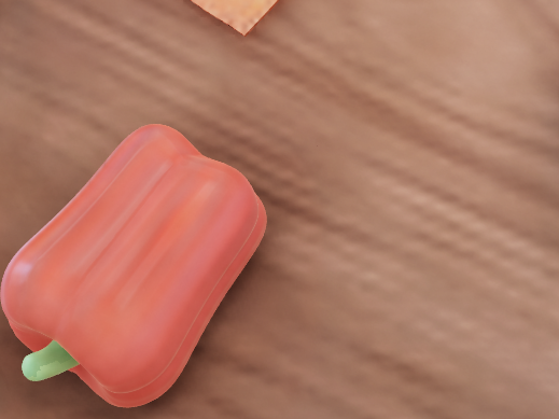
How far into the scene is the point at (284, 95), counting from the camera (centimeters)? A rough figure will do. 58 cm from the camera.
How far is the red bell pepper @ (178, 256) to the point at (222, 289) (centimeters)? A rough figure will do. Looks like 2 cm.
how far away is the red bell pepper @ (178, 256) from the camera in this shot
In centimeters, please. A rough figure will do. Estimated at 54 cm.
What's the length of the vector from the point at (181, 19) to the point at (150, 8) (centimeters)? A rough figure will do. About 1 cm, straight-line.
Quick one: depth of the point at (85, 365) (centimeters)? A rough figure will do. It's roughly 53 cm from the lens.
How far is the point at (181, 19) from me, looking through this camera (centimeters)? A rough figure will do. It's roughly 59 cm from the lens.
